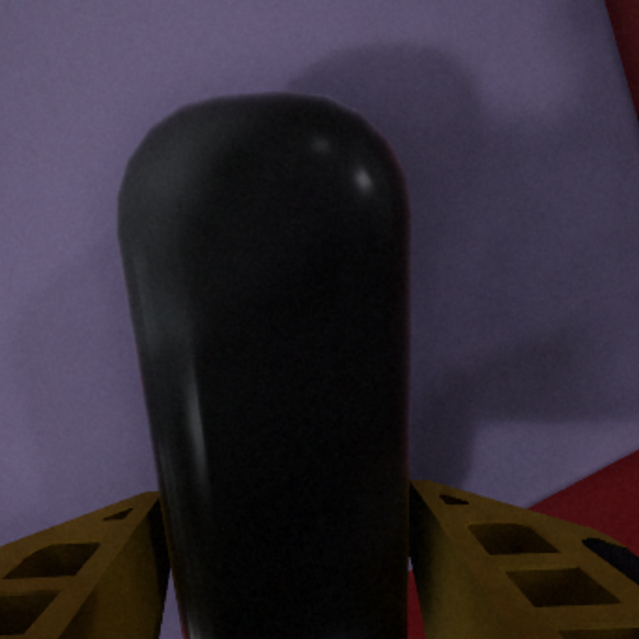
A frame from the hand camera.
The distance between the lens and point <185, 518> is 63 mm.
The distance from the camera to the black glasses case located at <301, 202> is 55 mm.
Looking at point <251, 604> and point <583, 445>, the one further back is point <583, 445>.
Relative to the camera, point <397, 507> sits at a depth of 68 mm.
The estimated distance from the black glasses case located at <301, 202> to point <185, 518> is 56 mm.
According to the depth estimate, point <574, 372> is 118 mm from the camera.
